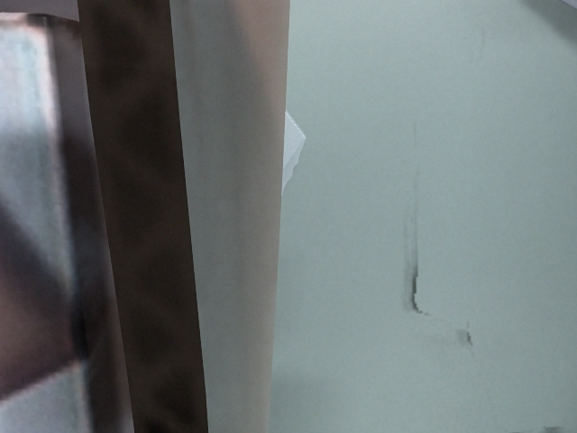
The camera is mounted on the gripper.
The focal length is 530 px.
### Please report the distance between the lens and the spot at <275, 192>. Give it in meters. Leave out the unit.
0.068

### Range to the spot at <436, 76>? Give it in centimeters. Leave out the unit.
27.1

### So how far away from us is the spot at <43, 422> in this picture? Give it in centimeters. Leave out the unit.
8.0

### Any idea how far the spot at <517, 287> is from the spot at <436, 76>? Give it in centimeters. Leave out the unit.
12.5

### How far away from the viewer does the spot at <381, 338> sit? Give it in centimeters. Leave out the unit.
30.1

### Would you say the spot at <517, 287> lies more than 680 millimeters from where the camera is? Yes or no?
no

